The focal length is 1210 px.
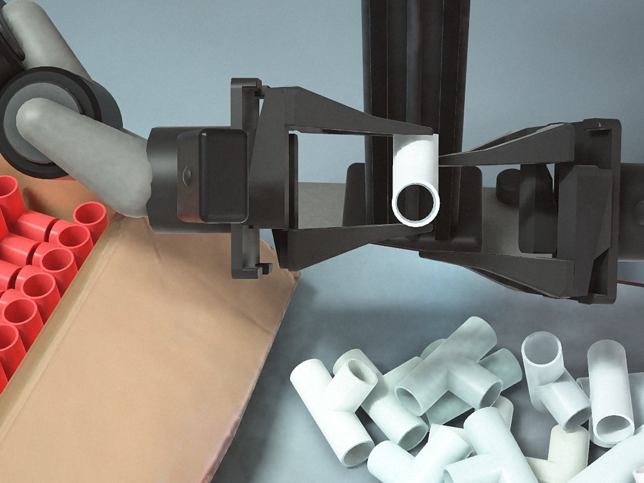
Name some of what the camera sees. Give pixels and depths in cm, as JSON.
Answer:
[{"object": "white tee", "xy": [413, 476], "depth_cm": 71.2}]

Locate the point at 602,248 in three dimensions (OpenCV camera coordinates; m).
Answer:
(0.153, 0.004, 0.657)

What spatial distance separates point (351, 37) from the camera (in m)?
2.04

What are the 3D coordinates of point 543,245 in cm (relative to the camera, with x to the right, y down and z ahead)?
(12.7, 0.3, 69.7)

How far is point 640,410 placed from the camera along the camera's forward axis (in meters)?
0.75

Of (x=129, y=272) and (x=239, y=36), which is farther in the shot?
(x=239, y=36)

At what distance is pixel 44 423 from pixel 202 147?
0.742ft

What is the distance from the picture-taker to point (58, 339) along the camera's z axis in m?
0.70

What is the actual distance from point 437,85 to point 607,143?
0.55m

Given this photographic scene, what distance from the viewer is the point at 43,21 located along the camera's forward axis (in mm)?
641

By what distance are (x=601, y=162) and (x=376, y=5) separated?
49.2 centimetres

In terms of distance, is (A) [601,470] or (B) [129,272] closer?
(A) [601,470]

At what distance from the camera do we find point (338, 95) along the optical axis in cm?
194.3

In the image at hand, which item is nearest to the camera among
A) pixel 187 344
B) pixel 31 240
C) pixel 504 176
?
pixel 187 344

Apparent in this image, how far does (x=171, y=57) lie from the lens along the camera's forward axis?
2.03 metres

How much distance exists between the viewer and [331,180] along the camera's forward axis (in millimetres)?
1812

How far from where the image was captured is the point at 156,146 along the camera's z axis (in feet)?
2.04

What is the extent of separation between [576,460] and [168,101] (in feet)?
4.38
